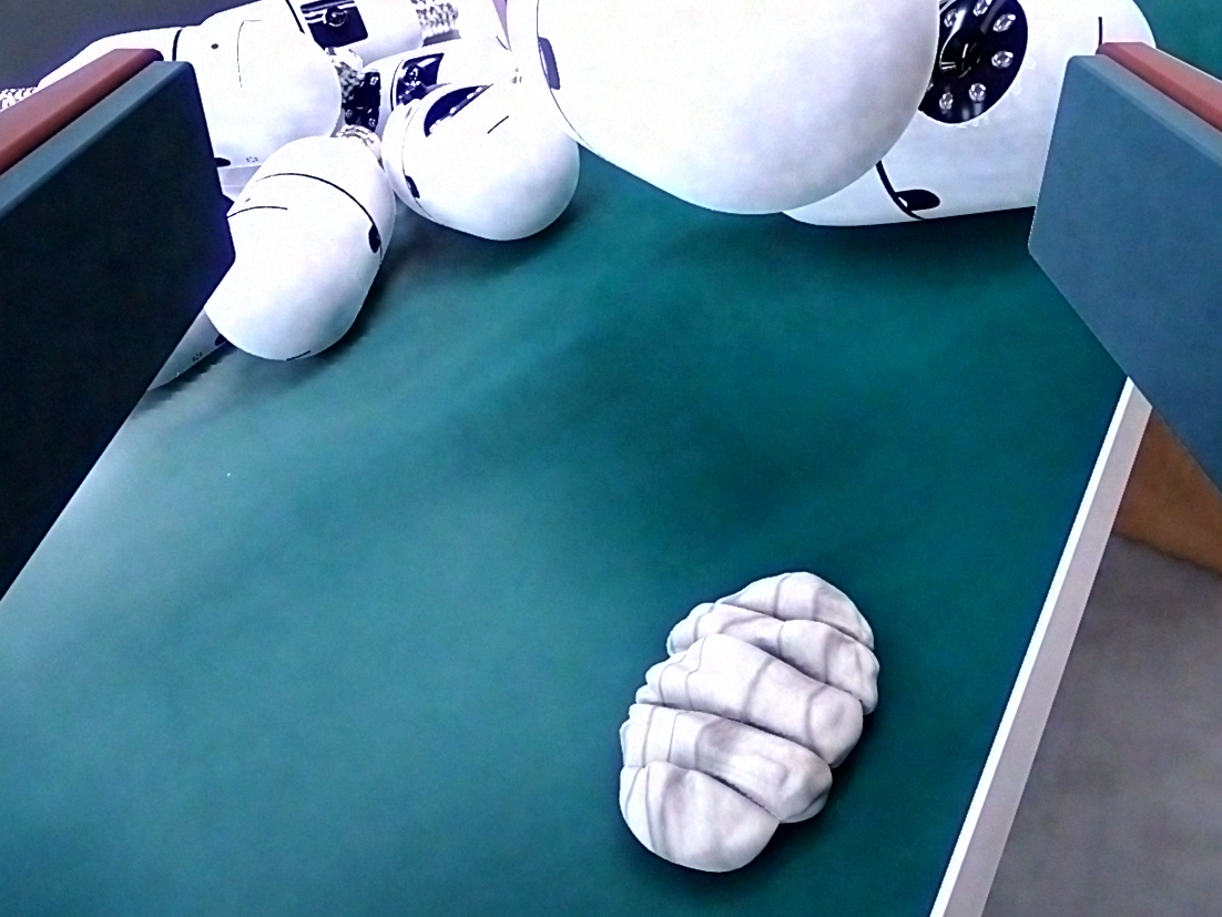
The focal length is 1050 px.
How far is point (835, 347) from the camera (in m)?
0.290
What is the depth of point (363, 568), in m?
0.298
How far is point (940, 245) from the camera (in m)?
0.311
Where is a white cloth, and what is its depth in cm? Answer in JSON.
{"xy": [719, 747], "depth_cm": 17.3}
